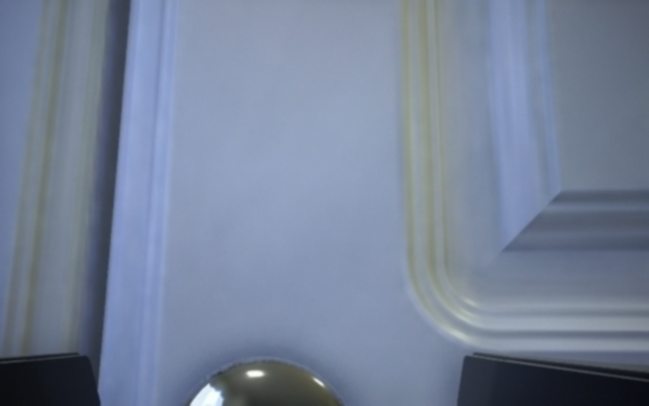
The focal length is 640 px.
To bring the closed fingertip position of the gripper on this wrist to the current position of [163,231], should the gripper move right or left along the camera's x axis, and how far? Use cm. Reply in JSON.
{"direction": "left", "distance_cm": 2.4}

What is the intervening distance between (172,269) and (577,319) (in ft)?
0.256

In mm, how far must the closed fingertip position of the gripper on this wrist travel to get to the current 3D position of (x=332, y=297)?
26

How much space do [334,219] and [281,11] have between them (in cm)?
4.6

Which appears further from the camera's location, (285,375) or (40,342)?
(40,342)

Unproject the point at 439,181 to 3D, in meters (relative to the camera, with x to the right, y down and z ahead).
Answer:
(0.023, -0.004, 0.131)

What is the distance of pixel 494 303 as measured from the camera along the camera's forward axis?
4.94 inches

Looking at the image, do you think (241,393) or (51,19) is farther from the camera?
(51,19)

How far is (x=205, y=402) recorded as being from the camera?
9.9 cm

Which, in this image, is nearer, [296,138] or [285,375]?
[285,375]

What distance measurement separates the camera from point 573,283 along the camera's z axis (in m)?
0.127

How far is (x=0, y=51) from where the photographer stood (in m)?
0.138

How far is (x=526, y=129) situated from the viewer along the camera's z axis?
131mm

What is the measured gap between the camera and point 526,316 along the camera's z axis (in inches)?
4.86

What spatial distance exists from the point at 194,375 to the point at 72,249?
3.7 centimetres

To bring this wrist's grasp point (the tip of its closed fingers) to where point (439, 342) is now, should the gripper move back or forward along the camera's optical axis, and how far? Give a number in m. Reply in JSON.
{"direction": "forward", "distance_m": 0.020}

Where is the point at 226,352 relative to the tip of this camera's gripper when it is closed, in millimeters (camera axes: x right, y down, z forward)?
(-11, 1, 21)

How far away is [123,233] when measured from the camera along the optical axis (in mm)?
131

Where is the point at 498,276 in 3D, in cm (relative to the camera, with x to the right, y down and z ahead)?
(3.4, 1.5, 12.8)

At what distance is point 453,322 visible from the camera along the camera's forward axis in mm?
121

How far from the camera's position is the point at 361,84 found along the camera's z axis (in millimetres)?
132

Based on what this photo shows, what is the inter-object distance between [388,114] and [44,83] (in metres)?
0.073

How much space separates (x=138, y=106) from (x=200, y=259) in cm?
3.7

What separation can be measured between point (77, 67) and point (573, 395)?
4.78 inches

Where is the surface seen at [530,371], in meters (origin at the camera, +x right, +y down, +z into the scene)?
(0.021, 0.018, 0.067)
